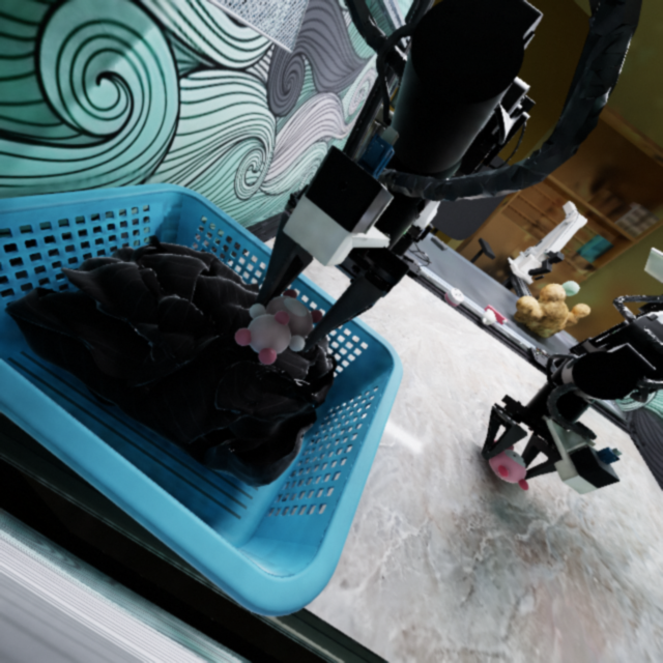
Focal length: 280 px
estimated depth of point (74, 4): 195 millimetres.
viewer distance to the lumpy brown figurine at pixel (542, 317): 898 millimetres.
the crumpled black cloth at pixel (154, 319) / the lumpy brown figurine at pixel (542, 317) distance: 1065 millimetres.
range point (74, 4) to the small pink figurine at pixel (516, 470): 663 millimetres.
more remote of the small pink figurine at pixel (516, 470) and the crumpled black cloth at pixel (154, 319): The small pink figurine.
point (178, 154) observed depth: 353 millimetres.
point (306, 31) z-depth: 426 millimetres.
depth at point (241, 150): 464 millimetres.
